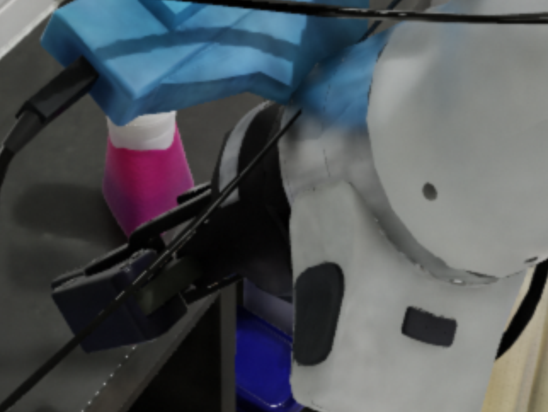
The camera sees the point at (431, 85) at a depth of 41cm.
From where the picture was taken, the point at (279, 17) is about 47cm away.
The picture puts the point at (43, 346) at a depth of 80cm.
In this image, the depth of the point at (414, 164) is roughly 42cm.
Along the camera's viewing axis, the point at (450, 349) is 46cm out.
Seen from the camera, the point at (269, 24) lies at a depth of 47cm.
